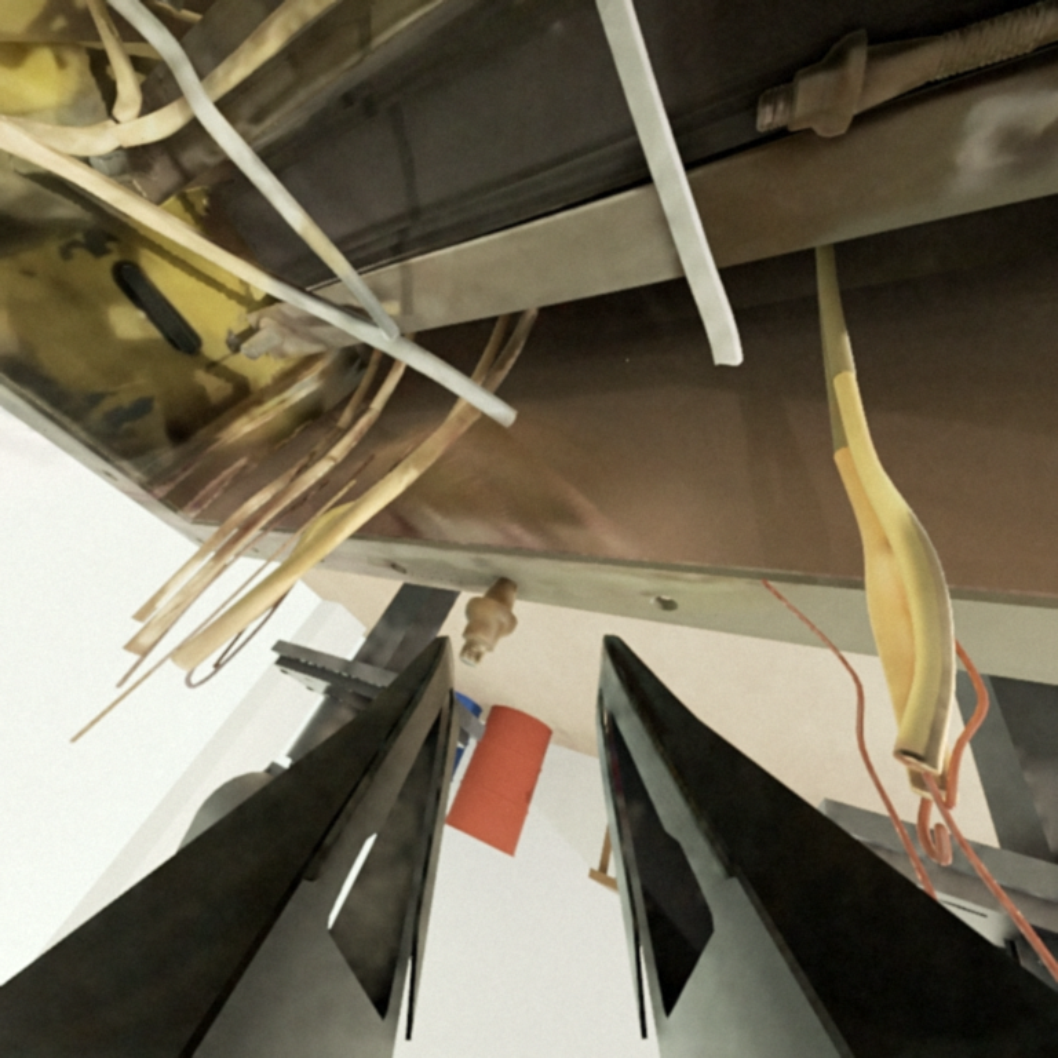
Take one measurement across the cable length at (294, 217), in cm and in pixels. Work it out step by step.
Real size: about 18.0 cm
Endpoints: (137, 15), (390, 341)
Size in pixels = sqrt((390 - 137)^2 + (341 - 15)^2) = 413 px
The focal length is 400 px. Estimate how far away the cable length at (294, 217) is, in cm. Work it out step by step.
Distance = focal length * real size / size in pixels = 400 * 18.0 / 413 = 17.4 cm
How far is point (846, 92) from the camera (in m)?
0.131
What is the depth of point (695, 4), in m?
0.138
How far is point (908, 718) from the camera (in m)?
0.080
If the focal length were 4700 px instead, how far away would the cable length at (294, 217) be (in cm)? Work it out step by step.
Distance = focal length * real size / size in pixels = 4700 * 18.0 / 413 = 204.8 cm
